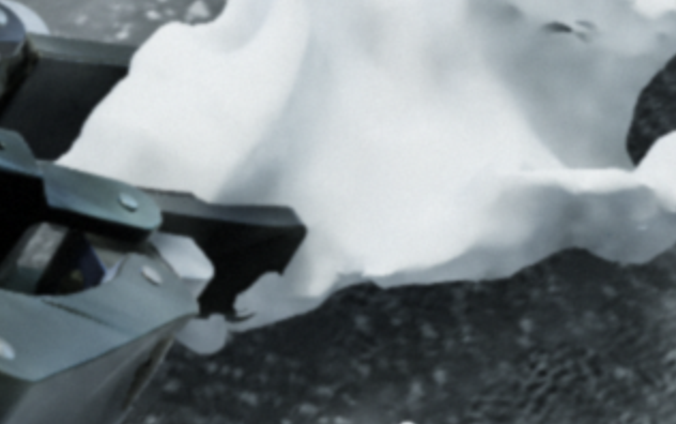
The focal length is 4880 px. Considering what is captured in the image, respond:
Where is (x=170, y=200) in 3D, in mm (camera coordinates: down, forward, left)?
(-2, 782, 27)

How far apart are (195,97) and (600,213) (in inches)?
2.70

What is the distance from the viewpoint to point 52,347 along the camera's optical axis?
0.721m

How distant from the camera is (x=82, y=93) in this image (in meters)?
0.808

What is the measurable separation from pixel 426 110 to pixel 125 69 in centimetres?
5.2

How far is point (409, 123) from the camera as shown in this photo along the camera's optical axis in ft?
2.675

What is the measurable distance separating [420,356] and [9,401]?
13.9cm

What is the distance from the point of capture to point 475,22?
81.4 centimetres

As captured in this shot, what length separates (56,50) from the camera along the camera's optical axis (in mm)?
801

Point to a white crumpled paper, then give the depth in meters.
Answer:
[383, 1], 0.825 meters

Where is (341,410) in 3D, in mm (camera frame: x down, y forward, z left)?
(34, 828, -1)

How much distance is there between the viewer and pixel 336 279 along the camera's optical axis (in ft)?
2.653

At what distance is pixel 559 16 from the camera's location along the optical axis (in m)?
0.808

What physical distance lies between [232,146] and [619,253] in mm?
70

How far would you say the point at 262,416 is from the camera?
2.710ft
